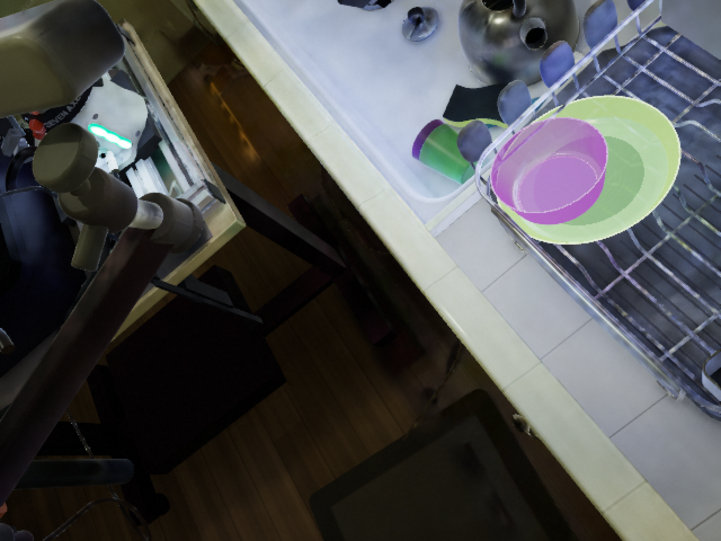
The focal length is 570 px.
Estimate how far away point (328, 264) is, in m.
1.654
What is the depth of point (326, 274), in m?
1.752
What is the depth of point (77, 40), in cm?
22.4
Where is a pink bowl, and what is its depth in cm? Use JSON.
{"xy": [545, 193], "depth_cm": 63.9}
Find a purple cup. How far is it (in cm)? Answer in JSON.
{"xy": [435, 124], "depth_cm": 93.6}
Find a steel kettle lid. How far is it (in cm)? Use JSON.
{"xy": [427, 16], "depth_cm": 107.8}
